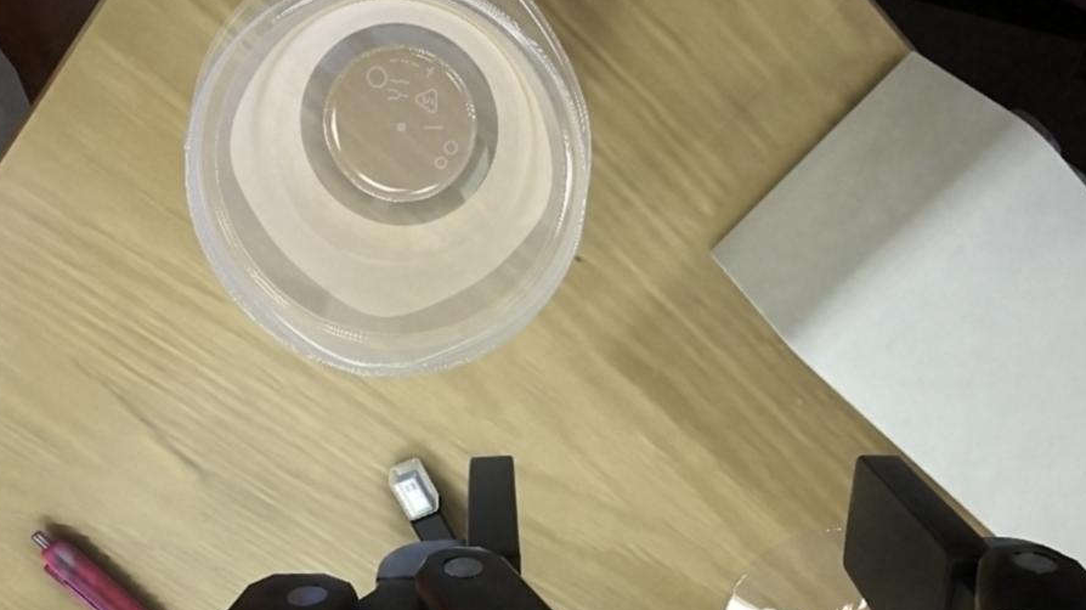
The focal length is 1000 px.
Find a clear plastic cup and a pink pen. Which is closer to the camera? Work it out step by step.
Clear plastic cup: pixel (436, 188), depth ≈ 28.6 cm
Pink pen: pixel (105, 593), depth ≈ 33.9 cm
Comparison: 28.6 < 33.9
Closer: clear plastic cup
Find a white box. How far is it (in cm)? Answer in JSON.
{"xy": [1039, 289], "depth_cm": 25.1}
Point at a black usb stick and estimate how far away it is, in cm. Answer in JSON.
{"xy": [423, 520], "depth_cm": 32.9}
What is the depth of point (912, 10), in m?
0.975
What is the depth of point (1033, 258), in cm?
24.7
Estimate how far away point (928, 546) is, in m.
0.137
